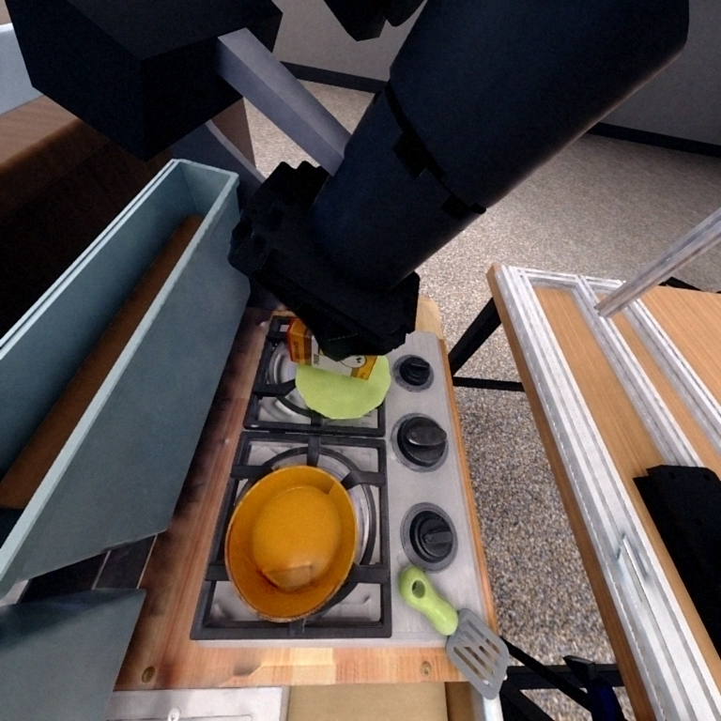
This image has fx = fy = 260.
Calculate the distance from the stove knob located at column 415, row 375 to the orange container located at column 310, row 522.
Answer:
17.0 cm.
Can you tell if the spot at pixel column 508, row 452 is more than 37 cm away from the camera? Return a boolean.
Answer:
True
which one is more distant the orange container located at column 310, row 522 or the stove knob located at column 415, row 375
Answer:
The stove knob.
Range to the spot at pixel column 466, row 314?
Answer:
113.7 cm.
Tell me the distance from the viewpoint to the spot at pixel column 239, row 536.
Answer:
17.2 cm.
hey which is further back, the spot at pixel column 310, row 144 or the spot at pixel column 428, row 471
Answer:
The spot at pixel column 428, row 471.
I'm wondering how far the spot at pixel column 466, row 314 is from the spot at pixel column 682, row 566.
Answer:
99.5 cm.
